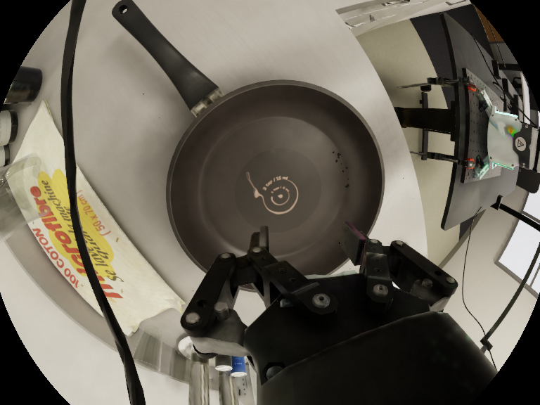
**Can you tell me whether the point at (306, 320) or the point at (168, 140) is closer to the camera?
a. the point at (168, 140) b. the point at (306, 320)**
b

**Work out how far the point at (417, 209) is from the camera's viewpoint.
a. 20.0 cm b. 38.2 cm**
b

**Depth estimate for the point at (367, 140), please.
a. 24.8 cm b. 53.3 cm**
a

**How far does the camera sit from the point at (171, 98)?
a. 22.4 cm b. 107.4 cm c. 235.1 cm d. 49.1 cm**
a

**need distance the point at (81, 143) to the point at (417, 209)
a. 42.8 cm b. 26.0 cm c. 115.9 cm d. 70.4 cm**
d

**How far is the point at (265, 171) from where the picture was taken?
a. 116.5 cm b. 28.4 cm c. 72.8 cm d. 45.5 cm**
b

